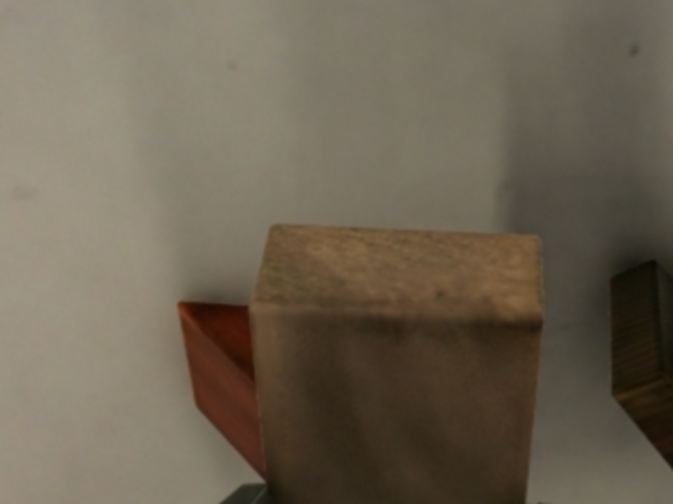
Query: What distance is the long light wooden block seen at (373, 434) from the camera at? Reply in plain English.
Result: 133 mm from the camera.
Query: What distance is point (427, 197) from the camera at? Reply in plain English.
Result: 213 mm from the camera.
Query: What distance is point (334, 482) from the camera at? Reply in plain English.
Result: 139 mm from the camera.
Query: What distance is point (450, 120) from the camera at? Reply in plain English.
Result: 202 mm from the camera.
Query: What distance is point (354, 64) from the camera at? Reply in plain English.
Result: 198 mm from the camera.
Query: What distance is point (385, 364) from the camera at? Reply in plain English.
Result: 126 mm from the camera.
